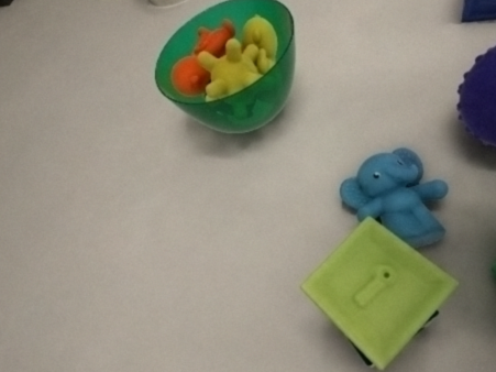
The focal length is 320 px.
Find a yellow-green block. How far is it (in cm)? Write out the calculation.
Pixel: (368, 293)
Edge pixels: (336, 248), (420, 327)
Apparent span = √((420 − 336)² + (327 − 248)²) = 115 px
Physical span ≈ 5.3 cm
Distance from the camera = focal length × physical span / apparent span = 320 × 5.3 / 115 = 14.7 cm
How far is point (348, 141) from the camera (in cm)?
32.4
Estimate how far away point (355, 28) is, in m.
0.392
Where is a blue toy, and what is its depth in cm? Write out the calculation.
Pixel: (387, 170)
Edge pixels: (361, 163), (440, 238)
Apparent span = √((440 − 361)² + (238 − 163)²) = 109 px
Physical span ≈ 8.8 cm
Distance from the camera = focal length × physical span / apparent span = 320 × 8.8 / 109 = 25.8 cm
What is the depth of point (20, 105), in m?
0.550
